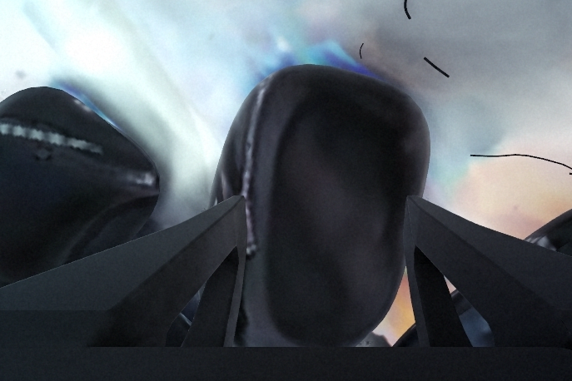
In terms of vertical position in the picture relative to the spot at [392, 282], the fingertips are further up.
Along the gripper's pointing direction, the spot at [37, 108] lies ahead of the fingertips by 0.062 m.
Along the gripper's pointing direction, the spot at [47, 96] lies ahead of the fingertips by 0.072 m.
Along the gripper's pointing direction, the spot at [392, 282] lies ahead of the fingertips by 0.056 m.
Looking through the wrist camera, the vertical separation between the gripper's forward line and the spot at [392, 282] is 0.071 m down.
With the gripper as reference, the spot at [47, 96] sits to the left.
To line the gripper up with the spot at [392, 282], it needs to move 0.030 m right.
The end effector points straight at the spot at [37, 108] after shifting 0.107 m left and 0.007 m up.
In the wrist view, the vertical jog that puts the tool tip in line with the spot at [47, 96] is 0.008 m up.
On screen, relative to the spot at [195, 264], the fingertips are higher.
